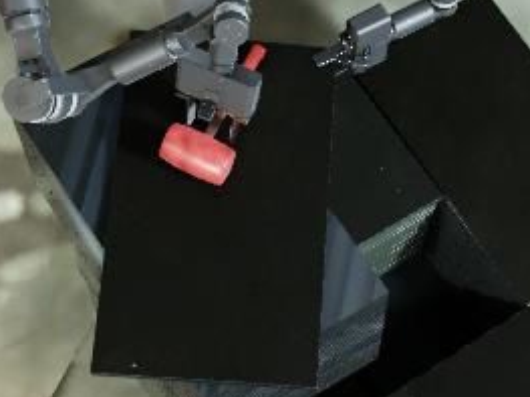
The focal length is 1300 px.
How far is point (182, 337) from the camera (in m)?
2.28
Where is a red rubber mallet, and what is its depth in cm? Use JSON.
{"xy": [198, 146], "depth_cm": 231.4}
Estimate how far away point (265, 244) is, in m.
2.35
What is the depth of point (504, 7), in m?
3.67
